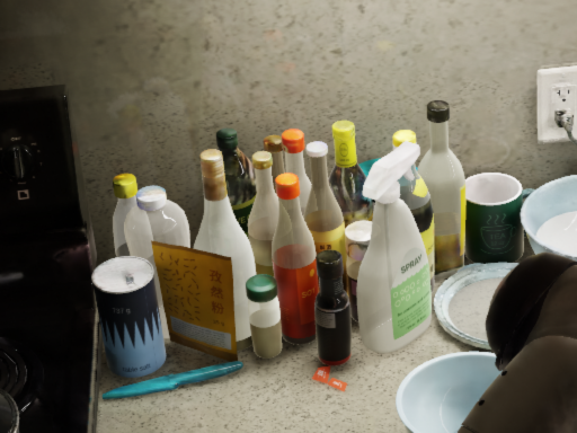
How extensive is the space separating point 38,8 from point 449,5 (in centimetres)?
54.6

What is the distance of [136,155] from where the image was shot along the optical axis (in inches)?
90.55

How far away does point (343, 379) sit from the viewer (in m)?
2.134

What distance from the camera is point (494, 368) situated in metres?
2.025

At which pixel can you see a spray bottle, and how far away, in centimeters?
[408,298], 214.1 centimeters

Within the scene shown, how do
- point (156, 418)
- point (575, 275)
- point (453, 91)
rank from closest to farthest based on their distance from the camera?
point (575, 275), point (156, 418), point (453, 91)

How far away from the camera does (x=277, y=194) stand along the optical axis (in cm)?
209.2

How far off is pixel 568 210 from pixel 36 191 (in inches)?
29.51

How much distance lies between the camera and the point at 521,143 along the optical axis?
2.321 m

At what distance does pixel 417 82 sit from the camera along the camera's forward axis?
226.1cm

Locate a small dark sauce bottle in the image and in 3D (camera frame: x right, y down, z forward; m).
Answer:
(336, 303), at (0.061, 0.112, 2.105)

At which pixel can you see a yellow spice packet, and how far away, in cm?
(198,290), 214.4 cm

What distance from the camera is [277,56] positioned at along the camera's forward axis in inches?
87.76

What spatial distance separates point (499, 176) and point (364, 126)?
0.682ft

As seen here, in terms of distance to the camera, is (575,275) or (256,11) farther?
(256,11)

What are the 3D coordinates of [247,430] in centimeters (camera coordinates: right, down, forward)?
(-5.2, 26.9, 206.4)

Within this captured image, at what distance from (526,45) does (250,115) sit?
1.281ft

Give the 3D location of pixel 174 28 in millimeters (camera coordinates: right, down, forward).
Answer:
(-153, -251, 2199)

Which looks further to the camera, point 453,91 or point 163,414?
point 453,91

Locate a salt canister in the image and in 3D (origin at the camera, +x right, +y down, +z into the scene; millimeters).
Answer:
[121, 315], at (-216, 127, 2118)

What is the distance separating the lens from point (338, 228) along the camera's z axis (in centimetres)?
217.1
